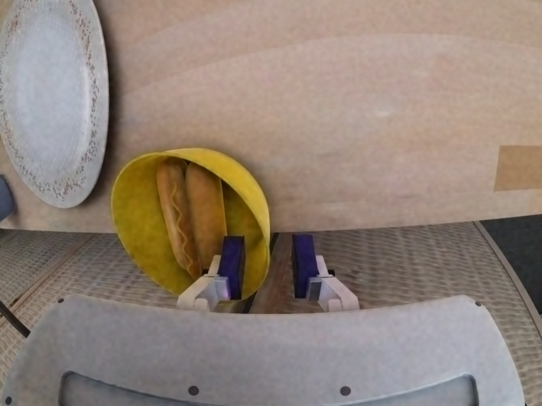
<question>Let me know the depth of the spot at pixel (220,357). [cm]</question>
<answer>7.4</answer>
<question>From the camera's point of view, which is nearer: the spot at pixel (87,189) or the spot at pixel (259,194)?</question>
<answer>spot at pixel (259,194)</answer>
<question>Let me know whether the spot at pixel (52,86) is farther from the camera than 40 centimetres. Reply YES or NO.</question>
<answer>NO</answer>
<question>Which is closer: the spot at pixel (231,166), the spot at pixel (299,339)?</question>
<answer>spot at pixel (299,339)</answer>
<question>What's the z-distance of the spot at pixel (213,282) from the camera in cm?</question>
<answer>12.0</answer>
